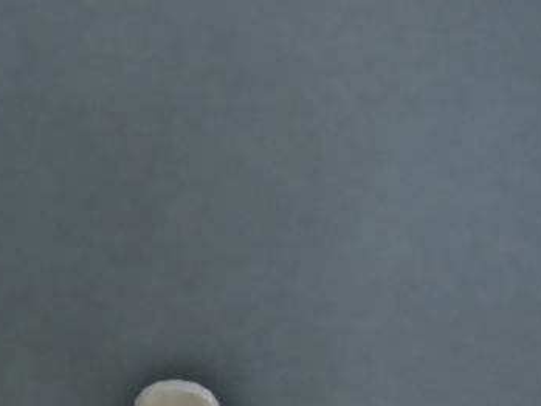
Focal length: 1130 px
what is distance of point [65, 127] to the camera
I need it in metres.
~0.081 metres.
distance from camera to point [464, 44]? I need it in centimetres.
~7.9 centimetres.
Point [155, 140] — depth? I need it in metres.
~0.082 metres.
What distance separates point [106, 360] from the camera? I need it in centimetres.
~9.0 centimetres.
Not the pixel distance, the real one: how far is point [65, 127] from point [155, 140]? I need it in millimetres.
~7 millimetres.
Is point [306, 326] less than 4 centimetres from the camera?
Nope.
